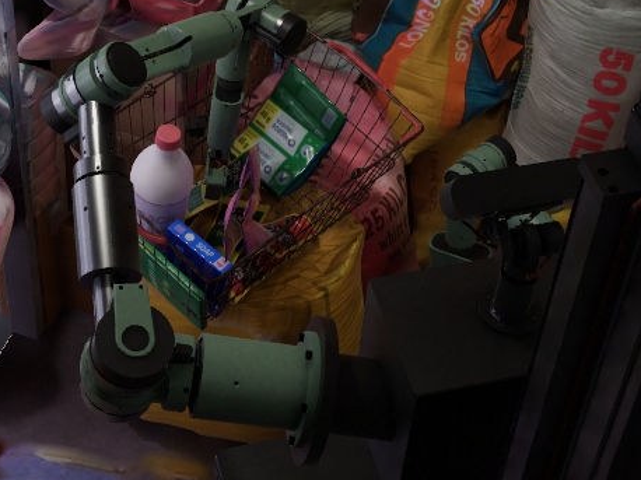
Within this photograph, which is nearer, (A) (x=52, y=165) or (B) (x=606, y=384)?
(B) (x=606, y=384)

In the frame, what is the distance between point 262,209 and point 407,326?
733 mm

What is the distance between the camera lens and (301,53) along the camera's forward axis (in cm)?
259.2

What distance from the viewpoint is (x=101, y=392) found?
5.061 feet

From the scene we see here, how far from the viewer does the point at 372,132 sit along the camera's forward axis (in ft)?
8.302

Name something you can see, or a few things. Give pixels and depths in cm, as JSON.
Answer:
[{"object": "wire basket", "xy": [406, 115], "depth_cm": 219.8}]

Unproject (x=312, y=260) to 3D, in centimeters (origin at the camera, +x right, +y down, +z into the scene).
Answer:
(-1.2, 3.3, 225.7)

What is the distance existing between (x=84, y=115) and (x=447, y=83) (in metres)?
0.890

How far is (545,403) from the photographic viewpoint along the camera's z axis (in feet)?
4.386

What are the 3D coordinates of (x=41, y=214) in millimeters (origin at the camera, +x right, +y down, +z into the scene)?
(-473, -43, 2449)

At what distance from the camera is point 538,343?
1334mm

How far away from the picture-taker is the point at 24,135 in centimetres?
230.0

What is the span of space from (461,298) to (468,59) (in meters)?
0.967

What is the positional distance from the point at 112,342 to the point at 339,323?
31.95 inches

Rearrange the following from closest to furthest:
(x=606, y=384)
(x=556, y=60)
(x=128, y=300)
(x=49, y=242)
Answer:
(x=606, y=384), (x=128, y=300), (x=556, y=60), (x=49, y=242)

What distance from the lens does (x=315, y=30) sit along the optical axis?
100.79 inches

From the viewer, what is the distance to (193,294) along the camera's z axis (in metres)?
2.062

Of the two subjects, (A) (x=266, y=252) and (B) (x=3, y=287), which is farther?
(B) (x=3, y=287)
